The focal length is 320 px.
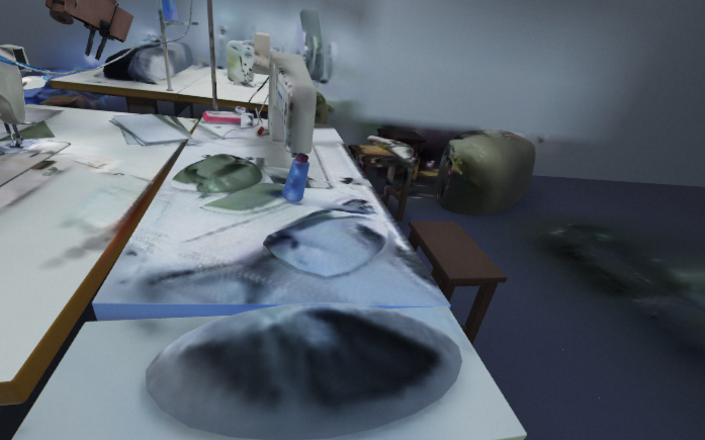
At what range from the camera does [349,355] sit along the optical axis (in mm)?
374

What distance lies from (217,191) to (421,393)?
595 millimetres

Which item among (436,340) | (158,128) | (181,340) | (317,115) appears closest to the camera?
(181,340)

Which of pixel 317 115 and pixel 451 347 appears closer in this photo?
pixel 451 347

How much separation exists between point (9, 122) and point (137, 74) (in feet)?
3.46

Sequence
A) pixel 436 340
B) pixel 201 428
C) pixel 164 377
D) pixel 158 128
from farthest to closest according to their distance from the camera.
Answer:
pixel 158 128 > pixel 436 340 > pixel 164 377 > pixel 201 428

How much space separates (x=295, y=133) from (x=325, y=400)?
0.63 meters

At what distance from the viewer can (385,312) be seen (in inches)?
17.73

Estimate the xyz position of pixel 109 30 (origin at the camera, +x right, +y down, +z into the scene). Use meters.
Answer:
(-0.846, -0.659, 1.093)

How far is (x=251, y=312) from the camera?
0.41 metres

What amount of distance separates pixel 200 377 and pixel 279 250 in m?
0.27

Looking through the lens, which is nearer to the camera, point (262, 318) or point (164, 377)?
point (164, 377)

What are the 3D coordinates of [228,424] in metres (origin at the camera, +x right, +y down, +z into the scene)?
(-0.118, 0.193, 0.305)

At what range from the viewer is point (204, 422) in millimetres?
306

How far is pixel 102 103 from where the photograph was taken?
2.40 meters

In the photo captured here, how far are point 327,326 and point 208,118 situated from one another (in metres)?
1.05

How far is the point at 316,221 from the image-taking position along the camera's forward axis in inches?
26.37

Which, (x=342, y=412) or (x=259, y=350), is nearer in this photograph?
(x=342, y=412)

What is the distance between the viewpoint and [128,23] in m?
1.12

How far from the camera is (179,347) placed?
356mm

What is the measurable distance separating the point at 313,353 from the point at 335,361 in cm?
2.7

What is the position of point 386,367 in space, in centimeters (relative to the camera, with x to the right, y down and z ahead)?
(3.8, 16.5, 36.6)

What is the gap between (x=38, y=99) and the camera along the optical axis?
1.97m
